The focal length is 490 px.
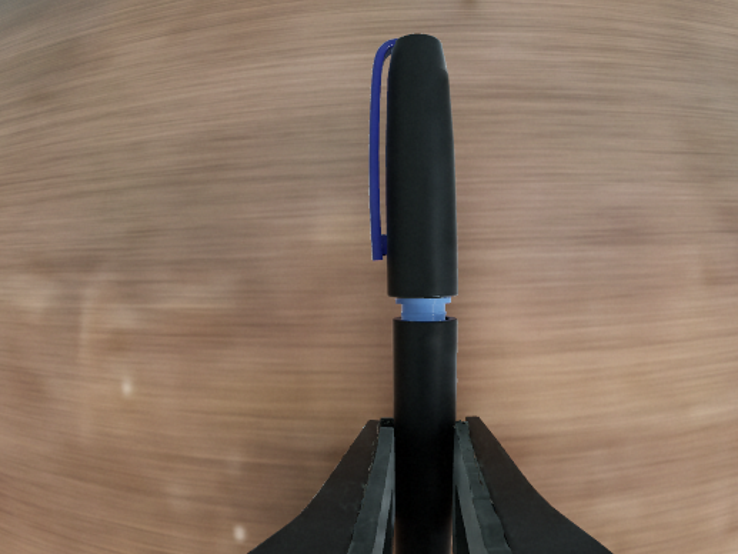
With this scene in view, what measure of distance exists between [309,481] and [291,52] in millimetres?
147

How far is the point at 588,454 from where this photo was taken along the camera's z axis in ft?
0.372

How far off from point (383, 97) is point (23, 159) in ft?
0.512

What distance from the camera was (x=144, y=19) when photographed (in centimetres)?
19.0

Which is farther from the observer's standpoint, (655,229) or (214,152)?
(214,152)

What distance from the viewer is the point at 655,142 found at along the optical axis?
0.141 m

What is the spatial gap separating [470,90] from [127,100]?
0.134 meters

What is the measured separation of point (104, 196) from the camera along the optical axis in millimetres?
157

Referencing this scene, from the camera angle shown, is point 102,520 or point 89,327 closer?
point 102,520

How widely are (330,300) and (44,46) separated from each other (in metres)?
0.213

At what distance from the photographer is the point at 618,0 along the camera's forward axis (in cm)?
16.5

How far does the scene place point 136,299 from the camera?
0.143 meters

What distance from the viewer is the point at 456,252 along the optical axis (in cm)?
9.1

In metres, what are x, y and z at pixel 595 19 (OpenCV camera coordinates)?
(0.090, -0.103, 0.161)

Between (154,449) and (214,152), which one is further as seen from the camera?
(214,152)

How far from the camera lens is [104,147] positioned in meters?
0.165

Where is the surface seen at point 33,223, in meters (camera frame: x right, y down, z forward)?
(-0.131, -0.019, 0.158)
